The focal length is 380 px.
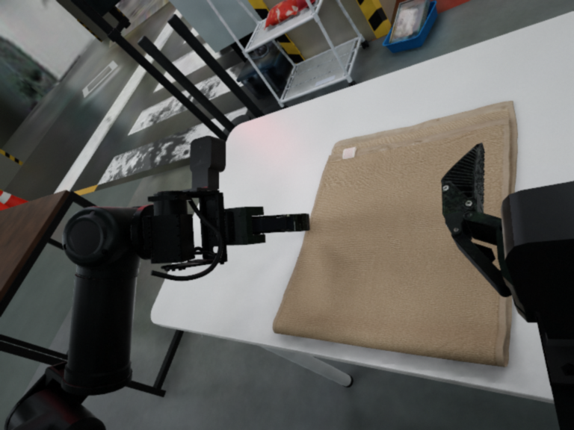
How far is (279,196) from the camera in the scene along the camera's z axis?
831mm

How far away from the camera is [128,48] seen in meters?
2.041

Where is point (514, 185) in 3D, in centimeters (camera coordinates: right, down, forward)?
(31.0, -4.0, 52.4)

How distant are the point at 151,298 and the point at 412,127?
2.125 metres

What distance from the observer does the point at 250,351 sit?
1700 mm

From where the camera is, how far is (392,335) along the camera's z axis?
1.630 feet

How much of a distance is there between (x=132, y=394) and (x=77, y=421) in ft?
5.930

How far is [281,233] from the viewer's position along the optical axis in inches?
30.07

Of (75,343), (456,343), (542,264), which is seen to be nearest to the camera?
(542,264)

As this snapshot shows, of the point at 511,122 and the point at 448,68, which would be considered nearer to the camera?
the point at 511,122

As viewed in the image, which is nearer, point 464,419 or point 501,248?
point 501,248

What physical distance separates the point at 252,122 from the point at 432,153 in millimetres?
592

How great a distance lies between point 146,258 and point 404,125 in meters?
0.507

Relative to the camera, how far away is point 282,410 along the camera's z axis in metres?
1.453

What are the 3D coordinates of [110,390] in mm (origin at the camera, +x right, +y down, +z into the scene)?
(-220, 220, 481)

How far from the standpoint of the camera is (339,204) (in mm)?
698

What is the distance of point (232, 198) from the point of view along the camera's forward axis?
94.0 cm
